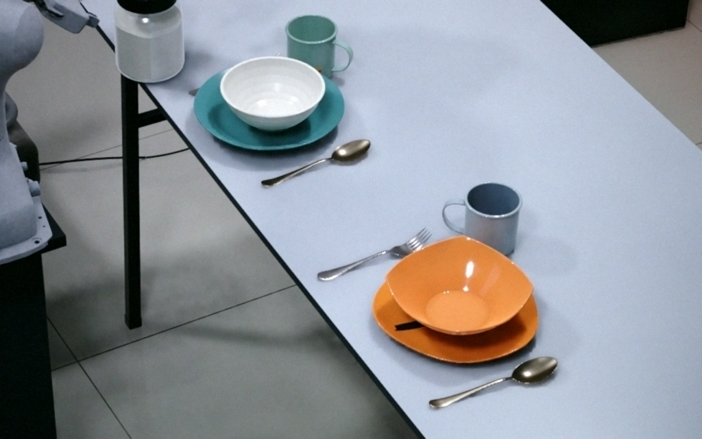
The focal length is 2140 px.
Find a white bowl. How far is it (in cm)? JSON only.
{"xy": [267, 92], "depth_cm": 353.3}
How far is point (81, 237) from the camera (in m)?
4.455
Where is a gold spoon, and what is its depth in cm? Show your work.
Position in the image: (547, 365)
Edge pixels: (429, 405), (557, 362)
Size in pixels = √((557 − 429)² + (405 − 362)²) = 135 px
Physical size ≈ 20.2 cm
Distance from the camera = focal length × physical size / size in pixels = 2140 × 20.2 / 135 = 320.2 cm
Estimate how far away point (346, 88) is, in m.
3.600
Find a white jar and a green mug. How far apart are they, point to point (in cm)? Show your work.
White jar: pixel (142, 57), depth ≈ 355.8 cm
Green mug: pixel (312, 46), depth ≈ 356.0 cm
Offset across the image ≈ 28.2 cm
Depth offset = 356.0 − 355.8 = 0.2 cm
Distance = √(offset across the image² + depth offset²) = √(28.2² + 0.2²) = 28.2 cm
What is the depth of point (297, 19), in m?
3.613
